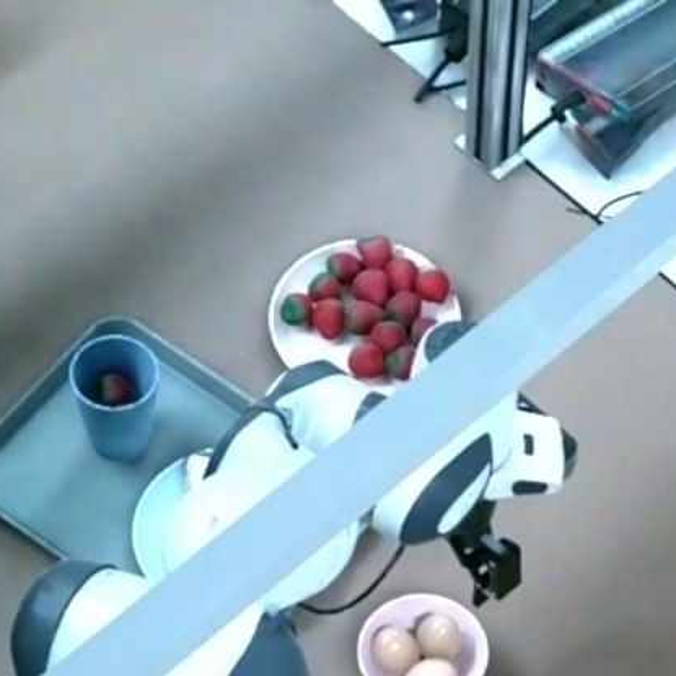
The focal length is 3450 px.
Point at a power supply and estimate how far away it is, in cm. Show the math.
Position in the image: (626, 57)
Endpoints: (597, 18), (673, 117)
Size in pixels = √((673 − 597)² + (117 − 18)²) = 125 px
True size ≈ 12.6 cm
Distance = focal length × true size ÷ size in pixels = 3450 × 12.6 ÷ 125 = 347.8 cm
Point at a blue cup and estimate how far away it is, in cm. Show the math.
Position in the image: (131, 360)
Endpoints: (78, 408), (157, 388)
Size in pixels = √((157 − 78)² + (408 − 388)²) = 81 px
True size ≈ 7.9 cm
Distance = focal length × true size ÷ size in pixels = 3450 × 7.9 ÷ 81 = 336.5 cm
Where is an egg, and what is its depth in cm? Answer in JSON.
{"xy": [393, 654], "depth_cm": 313.7}
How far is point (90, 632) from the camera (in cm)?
238.7
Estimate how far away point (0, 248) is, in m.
3.37
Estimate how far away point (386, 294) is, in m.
3.35
